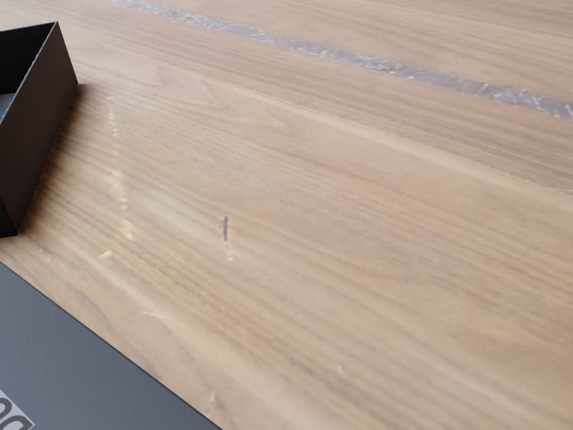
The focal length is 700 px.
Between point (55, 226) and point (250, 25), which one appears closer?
point (55, 226)

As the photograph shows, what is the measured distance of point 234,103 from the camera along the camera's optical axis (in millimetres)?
486

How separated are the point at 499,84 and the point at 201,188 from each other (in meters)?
0.204

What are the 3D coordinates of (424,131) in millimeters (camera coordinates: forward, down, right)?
(422, -50, 82)

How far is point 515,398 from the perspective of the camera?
0.262 m

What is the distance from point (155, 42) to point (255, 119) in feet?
0.613

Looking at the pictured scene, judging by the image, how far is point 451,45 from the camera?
51.3 cm

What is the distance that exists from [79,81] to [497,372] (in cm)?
41.1

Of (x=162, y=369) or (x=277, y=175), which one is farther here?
(x=277, y=175)

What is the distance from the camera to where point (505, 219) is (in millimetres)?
346

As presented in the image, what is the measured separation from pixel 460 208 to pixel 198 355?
0.152 m

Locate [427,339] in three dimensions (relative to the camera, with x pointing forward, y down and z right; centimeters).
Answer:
(29.0, 5.1, 5.7)

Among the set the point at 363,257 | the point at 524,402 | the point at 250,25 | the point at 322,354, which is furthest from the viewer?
the point at 250,25

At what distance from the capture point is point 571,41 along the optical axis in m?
0.492

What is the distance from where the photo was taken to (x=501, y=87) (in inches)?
17.80

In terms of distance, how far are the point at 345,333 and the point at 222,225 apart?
0.104 m

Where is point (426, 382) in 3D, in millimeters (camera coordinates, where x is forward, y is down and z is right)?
(273, 64, 53)

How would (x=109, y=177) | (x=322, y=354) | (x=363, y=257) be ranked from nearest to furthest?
(x=322, y=354), (x=363, y=257), (x=109, y=177)

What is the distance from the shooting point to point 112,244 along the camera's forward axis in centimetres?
37.1

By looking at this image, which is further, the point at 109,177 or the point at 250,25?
the point at 250,25

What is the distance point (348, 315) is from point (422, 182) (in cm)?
10.5

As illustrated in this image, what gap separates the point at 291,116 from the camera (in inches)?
18.06

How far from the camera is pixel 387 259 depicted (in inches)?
13.12
